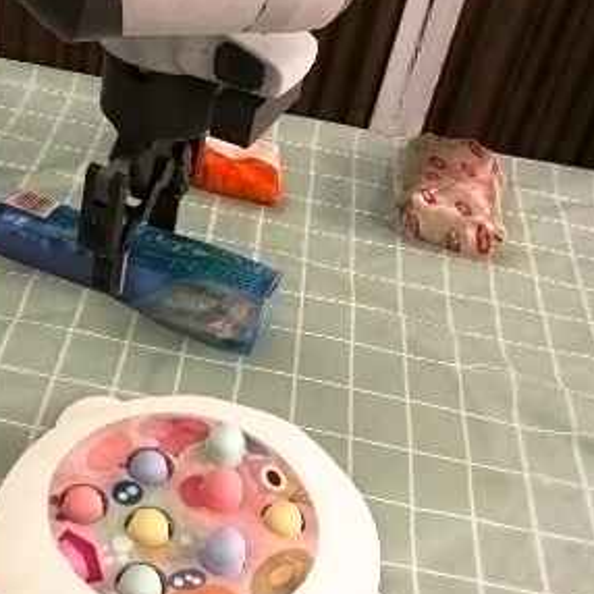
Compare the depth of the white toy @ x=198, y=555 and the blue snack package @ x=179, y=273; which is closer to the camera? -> white toy
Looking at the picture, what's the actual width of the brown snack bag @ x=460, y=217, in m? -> 0.089
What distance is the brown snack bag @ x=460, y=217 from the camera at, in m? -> 0.822
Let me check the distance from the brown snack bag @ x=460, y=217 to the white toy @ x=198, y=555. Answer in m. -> 0.428
